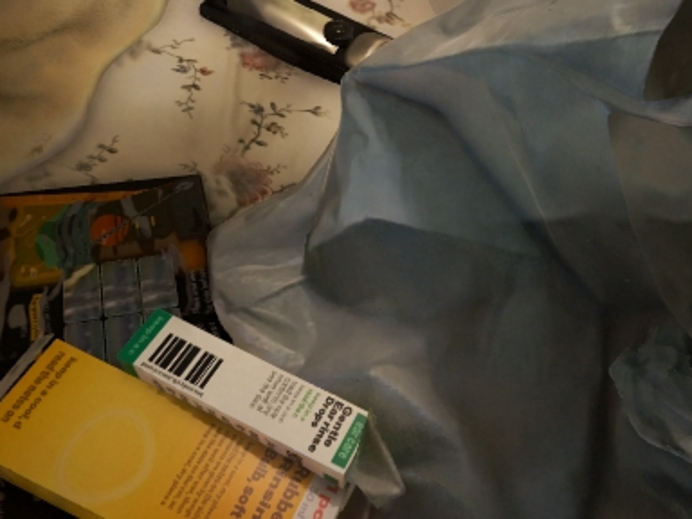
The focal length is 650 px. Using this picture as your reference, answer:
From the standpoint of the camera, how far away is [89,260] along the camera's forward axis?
330 millimetres

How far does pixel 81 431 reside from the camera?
0.242 meters

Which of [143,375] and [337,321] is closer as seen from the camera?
[143,375]

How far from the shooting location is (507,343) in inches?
10.39

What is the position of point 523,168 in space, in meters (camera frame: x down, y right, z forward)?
(-0.033, 0.064, 0.230)

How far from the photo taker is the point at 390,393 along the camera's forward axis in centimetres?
25.8

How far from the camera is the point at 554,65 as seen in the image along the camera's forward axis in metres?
0.190

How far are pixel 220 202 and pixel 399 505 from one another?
0.206 metres

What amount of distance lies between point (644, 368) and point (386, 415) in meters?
0.102

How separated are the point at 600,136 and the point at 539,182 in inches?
2.00

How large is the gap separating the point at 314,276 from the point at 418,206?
0.065 m

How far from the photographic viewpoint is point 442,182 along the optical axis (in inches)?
11.01

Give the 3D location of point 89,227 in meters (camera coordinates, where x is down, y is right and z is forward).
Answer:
(-0.016, -0.131, 0.341)

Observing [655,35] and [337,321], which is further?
[337,321]

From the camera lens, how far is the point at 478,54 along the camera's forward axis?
22.4 cm

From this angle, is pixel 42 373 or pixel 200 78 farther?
pixel 200 78

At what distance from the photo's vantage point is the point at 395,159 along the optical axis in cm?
28.7
